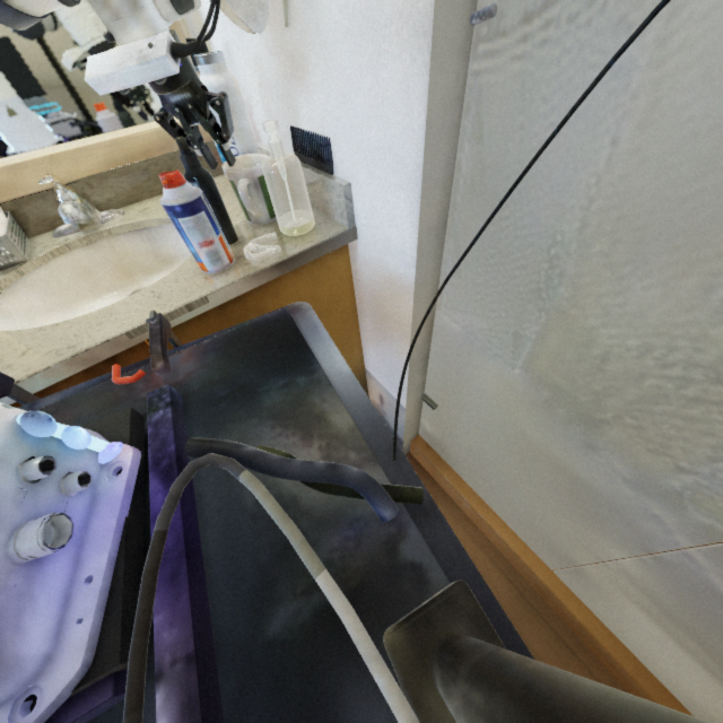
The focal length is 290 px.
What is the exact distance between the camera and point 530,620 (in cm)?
85.2

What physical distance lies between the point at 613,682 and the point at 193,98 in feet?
5.245

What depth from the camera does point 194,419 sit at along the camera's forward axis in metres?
0.325

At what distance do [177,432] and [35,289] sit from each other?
2.240 ft

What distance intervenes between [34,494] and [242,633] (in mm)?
169

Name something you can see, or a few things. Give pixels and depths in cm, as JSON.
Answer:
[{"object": "clear bottle", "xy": [293, 214], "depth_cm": 55.5}, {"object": "black comb", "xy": [311, 149], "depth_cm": 58.0}]

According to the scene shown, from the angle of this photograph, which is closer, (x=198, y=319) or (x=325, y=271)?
(x=198, y=319)

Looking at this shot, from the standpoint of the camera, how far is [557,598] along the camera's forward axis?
2.617 feet

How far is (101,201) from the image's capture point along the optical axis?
0.745 m

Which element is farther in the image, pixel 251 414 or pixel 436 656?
pixel 251 414

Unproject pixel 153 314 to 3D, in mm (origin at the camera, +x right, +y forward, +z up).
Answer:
(-278, 390, 63)

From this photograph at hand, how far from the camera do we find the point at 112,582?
0.204m

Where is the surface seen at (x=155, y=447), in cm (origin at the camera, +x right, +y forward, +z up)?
(-19.8, 28.0, -8.3)

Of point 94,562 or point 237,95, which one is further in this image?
point 237,95

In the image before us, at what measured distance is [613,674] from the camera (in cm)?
76.0

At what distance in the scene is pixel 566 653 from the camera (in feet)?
2.639

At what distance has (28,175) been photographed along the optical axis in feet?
2.136

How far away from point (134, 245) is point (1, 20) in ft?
1.562
